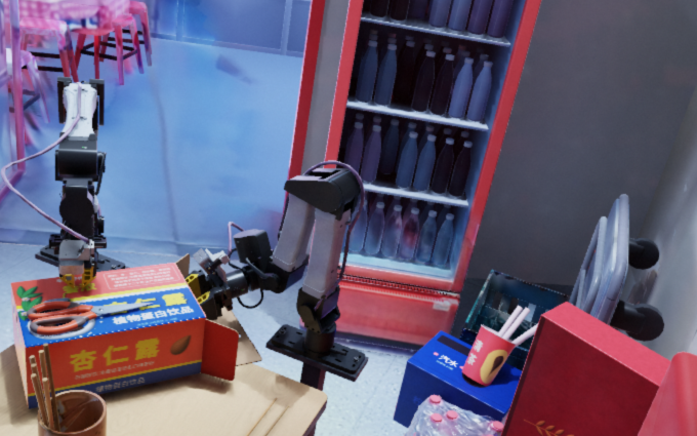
What's the range from the camera to the red paper cup at [485, 353]? Report lengths in metres. Answer: It's about 1.96 m away.
What's the range from the camera to the orange-handled scissors at [73, 320]? Report lengths in metres. Answer: It's about 1.25 m away.
What's the range from the camera to the surface at [136, 333]? Report lengths in metres. Answer: It's about 1.29 m away.
